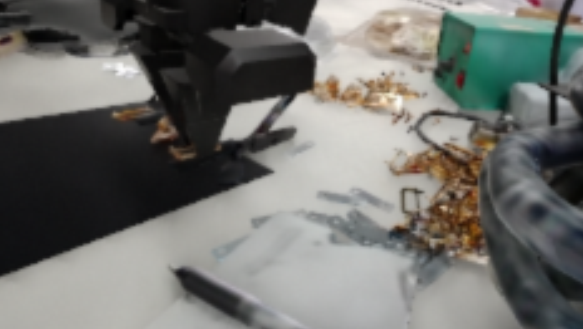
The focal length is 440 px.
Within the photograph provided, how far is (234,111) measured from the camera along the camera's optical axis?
1.496 ft

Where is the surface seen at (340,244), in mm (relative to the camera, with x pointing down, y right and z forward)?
(48, 34, 279)

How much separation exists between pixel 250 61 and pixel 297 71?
0.100ft

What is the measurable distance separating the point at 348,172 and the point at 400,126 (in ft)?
0.375

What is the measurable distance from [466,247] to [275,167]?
0.160 meters

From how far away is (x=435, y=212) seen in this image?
11.83 inches

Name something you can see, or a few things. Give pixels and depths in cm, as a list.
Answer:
- pen (242, 305): 22.4 cm
- green box (478, 66): 45.6 cm

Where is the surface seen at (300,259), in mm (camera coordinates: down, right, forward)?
(54, 9, 267)

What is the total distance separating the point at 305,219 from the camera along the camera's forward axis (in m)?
0.300

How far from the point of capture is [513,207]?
0.134 meters

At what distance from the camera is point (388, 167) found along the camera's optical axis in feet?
1.211

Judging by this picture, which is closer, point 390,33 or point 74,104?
point 74,104

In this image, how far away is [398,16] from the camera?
27.06 inches

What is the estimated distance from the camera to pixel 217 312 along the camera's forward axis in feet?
0.773

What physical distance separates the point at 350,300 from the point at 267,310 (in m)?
0.046

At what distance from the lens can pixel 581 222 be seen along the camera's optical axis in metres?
0.120

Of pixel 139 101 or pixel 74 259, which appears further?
pixel 139 101

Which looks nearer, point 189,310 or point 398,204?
point 189,310
